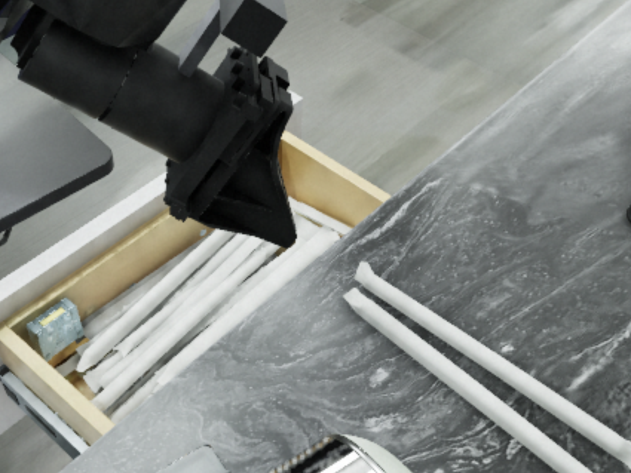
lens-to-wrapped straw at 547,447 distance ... 53.5 centimetres
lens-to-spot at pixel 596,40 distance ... 86.7 centimetres
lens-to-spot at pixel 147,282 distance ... 78.1 centimetres
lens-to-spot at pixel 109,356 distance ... 74.0 centimetres
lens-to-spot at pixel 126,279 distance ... 77.0 centimetres
